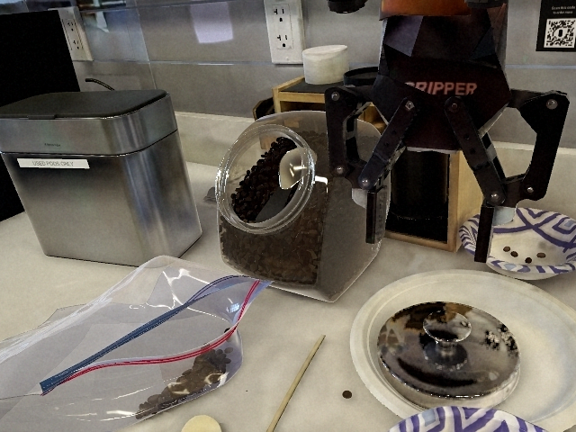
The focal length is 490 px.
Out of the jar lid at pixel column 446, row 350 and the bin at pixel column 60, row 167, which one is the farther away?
It would be the bin.
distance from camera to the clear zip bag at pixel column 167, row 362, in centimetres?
Estimated at 44.4 cm.
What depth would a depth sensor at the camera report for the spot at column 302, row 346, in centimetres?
That's 50.4 cm.
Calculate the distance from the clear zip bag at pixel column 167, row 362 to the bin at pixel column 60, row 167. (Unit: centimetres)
That's roughly 33.6 cm.
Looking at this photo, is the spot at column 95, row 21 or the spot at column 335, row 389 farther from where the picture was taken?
Probably the spot at column 95, row 21.
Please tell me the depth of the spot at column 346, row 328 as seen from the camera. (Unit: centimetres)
About 51.8 cm.
